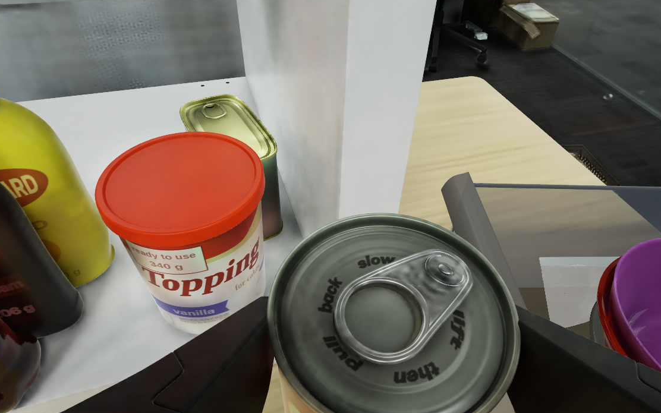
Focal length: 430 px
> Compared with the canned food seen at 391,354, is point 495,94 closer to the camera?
No
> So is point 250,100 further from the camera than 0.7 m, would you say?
No
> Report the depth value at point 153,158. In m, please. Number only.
0.268
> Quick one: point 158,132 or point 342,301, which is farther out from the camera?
point 158,132
